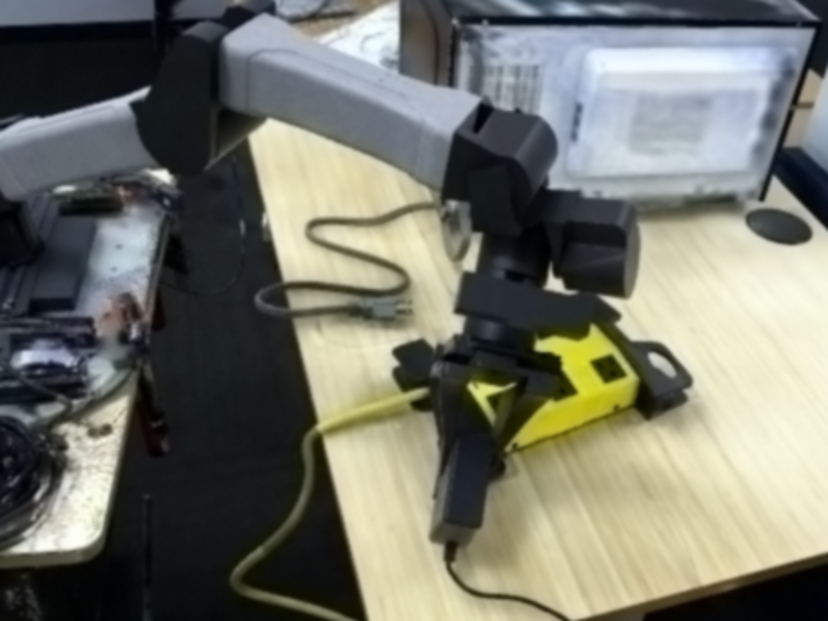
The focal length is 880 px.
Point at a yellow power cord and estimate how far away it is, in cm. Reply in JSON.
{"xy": [280, 534], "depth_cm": 76.2}
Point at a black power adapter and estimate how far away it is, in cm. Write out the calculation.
Pixel: (463, 500)
Edge pixels: (450, 560), (468, 430)
Apparent size = sqrt((468 - 450)**2 + (560 - 430)**2) = 131 px
Real size ~ 10.0 cm
Distance = focal length * real size / apparent size = 880 * 10.0 / 131 = 67.2 cm
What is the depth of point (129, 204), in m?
1.009
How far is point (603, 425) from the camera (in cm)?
83.1
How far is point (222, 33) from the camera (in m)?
0.614
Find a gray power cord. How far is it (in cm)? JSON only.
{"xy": [335, 247], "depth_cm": 97.9}
